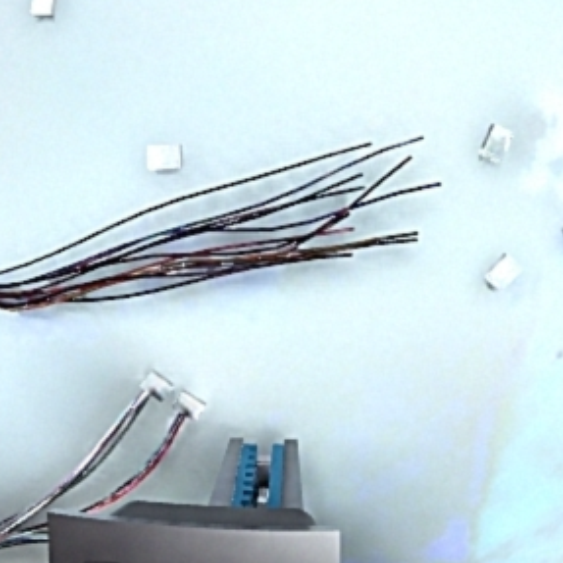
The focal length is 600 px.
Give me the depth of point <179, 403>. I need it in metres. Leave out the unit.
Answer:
0.170
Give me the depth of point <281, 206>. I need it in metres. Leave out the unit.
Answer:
0.142
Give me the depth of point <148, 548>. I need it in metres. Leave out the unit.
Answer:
0.051
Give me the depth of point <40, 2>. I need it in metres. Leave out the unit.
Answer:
0.142
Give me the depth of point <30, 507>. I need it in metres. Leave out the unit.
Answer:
0.182
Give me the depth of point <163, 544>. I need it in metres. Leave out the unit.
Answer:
0.051
